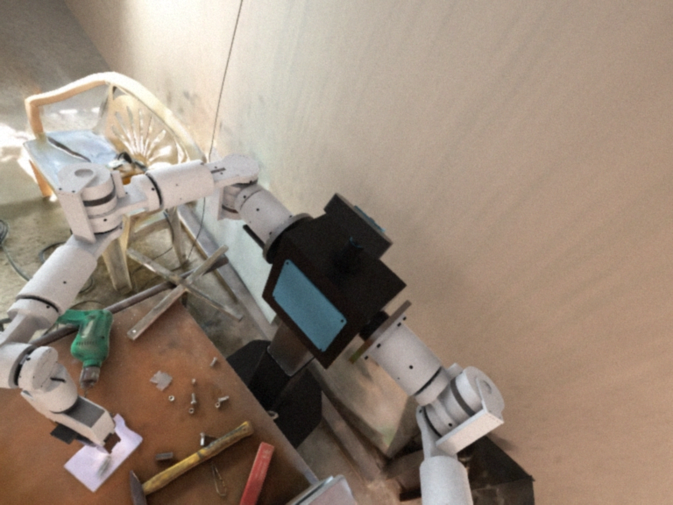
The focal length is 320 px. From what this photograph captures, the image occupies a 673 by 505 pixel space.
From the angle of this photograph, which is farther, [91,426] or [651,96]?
[651,96]

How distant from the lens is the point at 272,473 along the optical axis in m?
0.954

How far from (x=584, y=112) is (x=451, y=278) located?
1.955 feet

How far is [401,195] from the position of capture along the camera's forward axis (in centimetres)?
116.5

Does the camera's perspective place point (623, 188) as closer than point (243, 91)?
Yes

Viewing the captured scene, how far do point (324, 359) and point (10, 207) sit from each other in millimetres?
2304

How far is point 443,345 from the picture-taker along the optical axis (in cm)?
127.9

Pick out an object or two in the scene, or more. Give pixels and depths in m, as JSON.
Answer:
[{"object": "green electric drill", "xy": [92, 346], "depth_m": 0.940}, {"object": "red box", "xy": [253, 490], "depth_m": 0.883}, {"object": "yellow handled hammer", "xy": [202, 453], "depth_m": 0.907}, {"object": "white plastic chair", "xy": [97, 142], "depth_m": 2.007}]

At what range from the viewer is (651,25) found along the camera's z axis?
638 mm

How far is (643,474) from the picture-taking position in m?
1.184

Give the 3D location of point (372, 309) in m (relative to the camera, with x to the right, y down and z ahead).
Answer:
(0.080, 0.126, 0.713)

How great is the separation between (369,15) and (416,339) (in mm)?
1008

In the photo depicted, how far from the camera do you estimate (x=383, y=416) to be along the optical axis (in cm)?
173.1

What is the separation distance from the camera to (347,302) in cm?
71.3

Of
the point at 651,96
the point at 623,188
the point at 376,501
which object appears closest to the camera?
the point at 651,96

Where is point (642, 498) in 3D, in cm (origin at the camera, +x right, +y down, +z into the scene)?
(115.6, 92.8, 122.6)

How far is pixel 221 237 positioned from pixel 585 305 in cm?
197.6

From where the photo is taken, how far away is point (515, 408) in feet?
4.038
